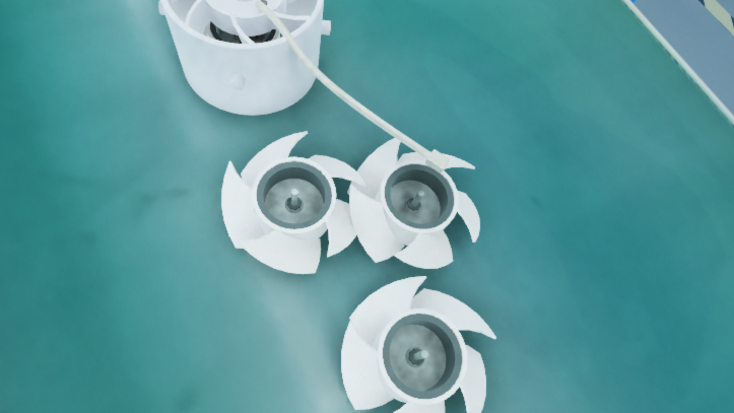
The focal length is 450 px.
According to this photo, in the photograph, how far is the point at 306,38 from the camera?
13.9 cm

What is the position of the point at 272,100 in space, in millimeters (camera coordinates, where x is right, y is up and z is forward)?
(-33, 36, 155)

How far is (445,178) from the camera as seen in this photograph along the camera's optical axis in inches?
5.72

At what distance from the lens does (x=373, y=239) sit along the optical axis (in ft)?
0.463

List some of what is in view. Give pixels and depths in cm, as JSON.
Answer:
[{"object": "white fan blade", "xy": [377, 350], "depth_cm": 12.2}]

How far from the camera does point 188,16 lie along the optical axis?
0.428 ft

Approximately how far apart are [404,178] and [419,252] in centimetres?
2.7

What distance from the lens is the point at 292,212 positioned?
5.52 inches

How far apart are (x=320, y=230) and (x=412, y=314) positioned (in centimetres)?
3.7

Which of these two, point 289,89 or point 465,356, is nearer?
point 465,356

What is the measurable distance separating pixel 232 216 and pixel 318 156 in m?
0.036

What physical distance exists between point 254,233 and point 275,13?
67mm

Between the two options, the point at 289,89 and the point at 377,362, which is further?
the point at 289,89

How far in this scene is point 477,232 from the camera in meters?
0.141

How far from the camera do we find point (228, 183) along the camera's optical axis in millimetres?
134

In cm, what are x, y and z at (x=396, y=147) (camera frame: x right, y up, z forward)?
(0.9, 1.9, 14.6)

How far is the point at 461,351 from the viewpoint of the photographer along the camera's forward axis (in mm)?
125
